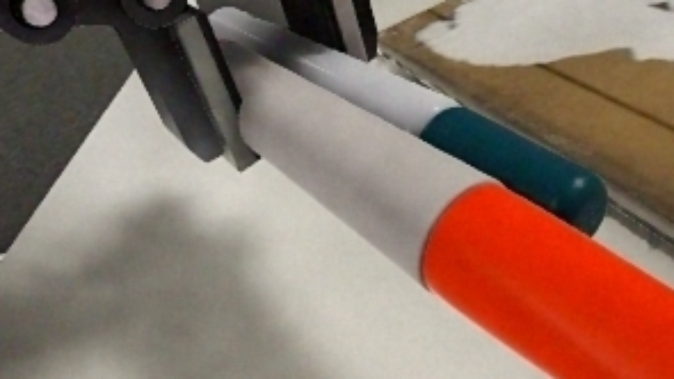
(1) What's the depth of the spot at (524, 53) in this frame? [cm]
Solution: 20.7 centimeters
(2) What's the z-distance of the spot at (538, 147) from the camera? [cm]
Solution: 9.0 centimeters
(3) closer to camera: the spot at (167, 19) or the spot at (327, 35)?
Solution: the spot at (167, 19)
